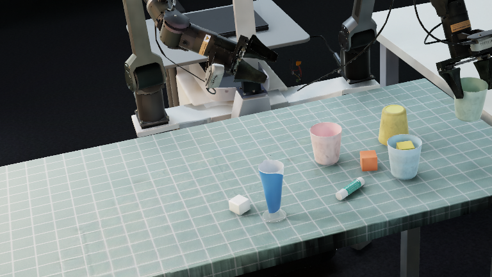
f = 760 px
depth of the green cup at (477, 89): 1.73 meters.
the white block at (242, 204) width across: 0.05 meters.
the pink cup at (325, 140) → the white block at (242, 204) length: 0.26 meters.
the pink cup at (325, 140) breadth: 0.07 meters.
point-to-point distance the orange block at (368, 165)–the green cup at (477, 89): 0.30 meters.
